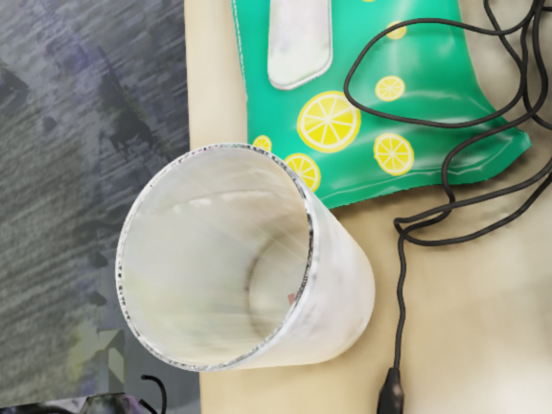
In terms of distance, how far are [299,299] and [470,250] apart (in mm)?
141

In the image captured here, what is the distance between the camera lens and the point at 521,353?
286 millimetres

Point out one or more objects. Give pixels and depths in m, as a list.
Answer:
- black usb cable (385,404): 0.297 m
- translucent cup (221,198): 0.282 m

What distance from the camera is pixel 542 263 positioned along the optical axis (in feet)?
0.964

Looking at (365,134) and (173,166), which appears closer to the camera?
(173,166)

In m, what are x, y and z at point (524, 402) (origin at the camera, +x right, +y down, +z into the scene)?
(0.121, 0.095, 0.280)

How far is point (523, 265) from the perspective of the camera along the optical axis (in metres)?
0.297

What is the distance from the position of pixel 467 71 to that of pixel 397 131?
0.170 feet

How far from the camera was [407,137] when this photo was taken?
313 mm

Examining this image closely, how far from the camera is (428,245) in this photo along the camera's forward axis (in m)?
0.315

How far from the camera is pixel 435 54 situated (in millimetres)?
324

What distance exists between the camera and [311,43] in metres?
0.342

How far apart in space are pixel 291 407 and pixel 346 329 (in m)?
0.075

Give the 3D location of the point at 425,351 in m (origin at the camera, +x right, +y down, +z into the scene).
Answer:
(0.080, 0.077, 0.306)

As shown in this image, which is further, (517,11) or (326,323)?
(517,11)

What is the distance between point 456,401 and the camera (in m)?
0.293

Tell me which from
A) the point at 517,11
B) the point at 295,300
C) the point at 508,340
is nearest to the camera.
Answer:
the point at 295,300

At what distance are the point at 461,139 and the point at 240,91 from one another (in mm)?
168
